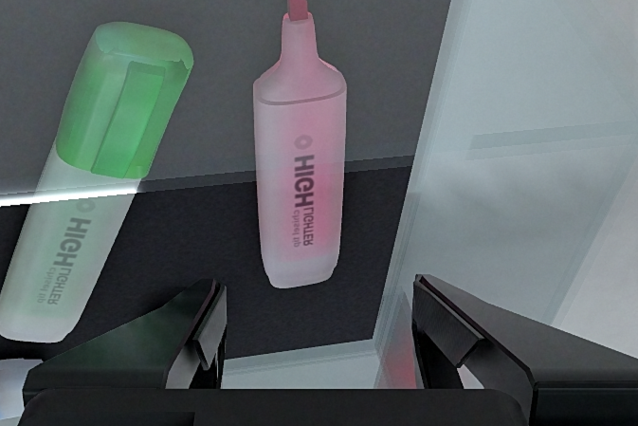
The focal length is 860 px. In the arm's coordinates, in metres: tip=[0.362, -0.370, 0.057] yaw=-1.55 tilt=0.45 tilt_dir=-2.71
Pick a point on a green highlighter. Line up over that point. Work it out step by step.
Green highlighter: pixel (48, 305)
Where the gripper would land: (283, 174)
Error right in the picture ≈ -0.070 m
Error up in the picture ≈ -0.043 m
Picture right, in the arm's axes = (cos(yaw), sin(yaw)) = (cos(-1.55), sin(-1.55)) = (0.021, -1.000)
Picture up, in the arm's axes = (-sin(yaw), cos(yaw)) = (1.000, 0.021)
Move = error right · picture right + error up · picture up = -0.070 · (0.021, -1.000) + (-0.043) · (1.000, 0.021) = (-0.044, 0.069) m
Target = tip + move = (0.362, -0.370) + (-0.044, 0.069) = (0.318, -0.301) m
Length of the move = √((-0.044)² + 0.069²) = 0.082 m
Already lined up (within 0.02 m)? 0.082 ≥ 0.02, so no
